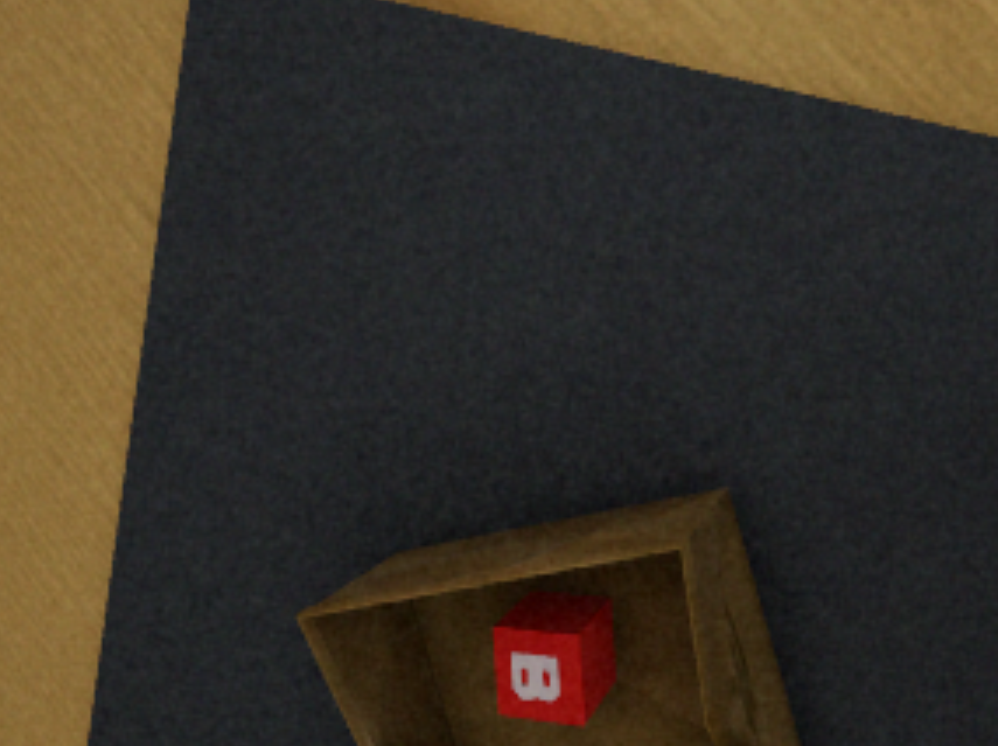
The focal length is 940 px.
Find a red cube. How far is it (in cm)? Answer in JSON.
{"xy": [530, 642], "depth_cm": 29.0}
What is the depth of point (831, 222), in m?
0.277
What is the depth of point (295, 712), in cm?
36.3
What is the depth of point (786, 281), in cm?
28.3
